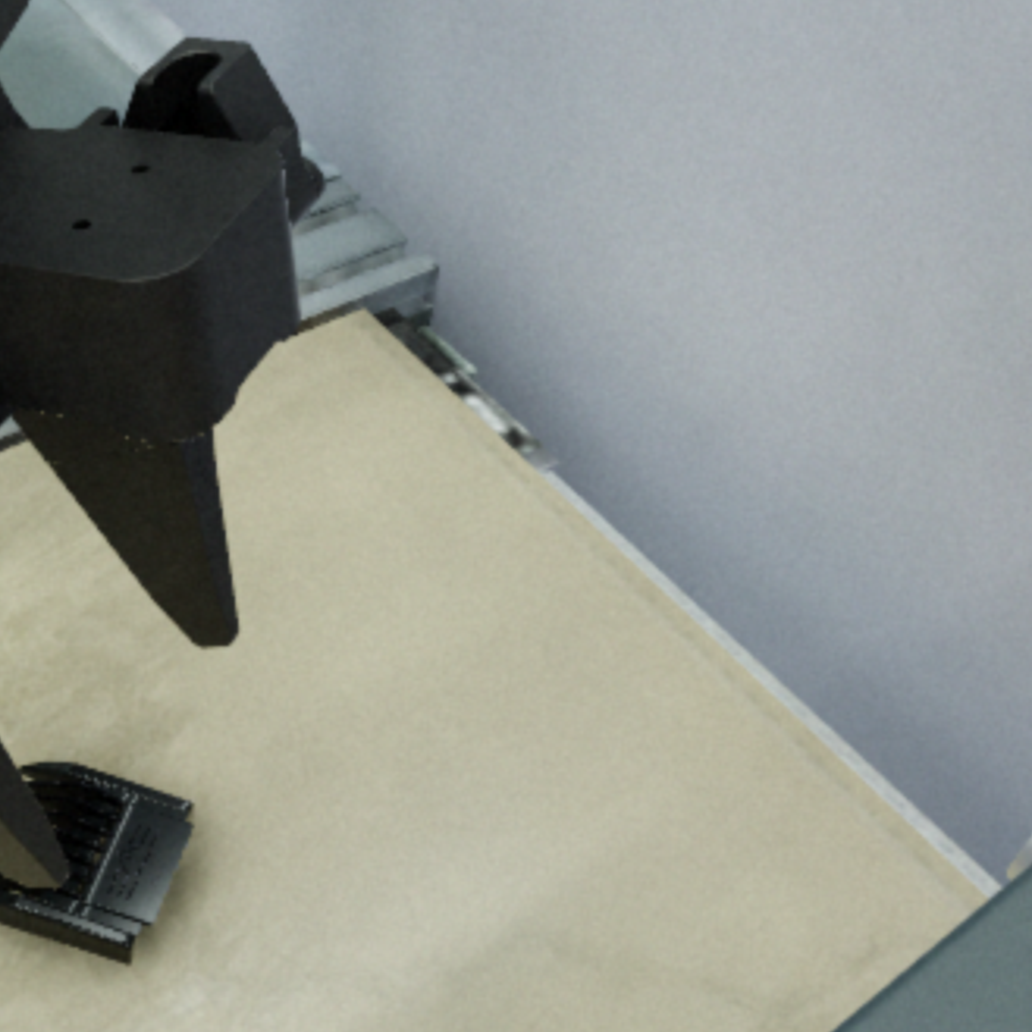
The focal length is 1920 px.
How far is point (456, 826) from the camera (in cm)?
52.7
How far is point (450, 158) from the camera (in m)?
0.674
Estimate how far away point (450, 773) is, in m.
0.540
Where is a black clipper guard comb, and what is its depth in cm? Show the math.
Pixel: (73, 798)
Edge pixels: (49, 940), (105, 772)
Apparent span = √((105 − 49)² + (940 − 772)²) = 177 px
Actual span ≈ 4.9 cm
Distance from the camera = focal length × actual span ÷ apparent span = 1920 × 4.9 ÷ 177 = 53.2 cm
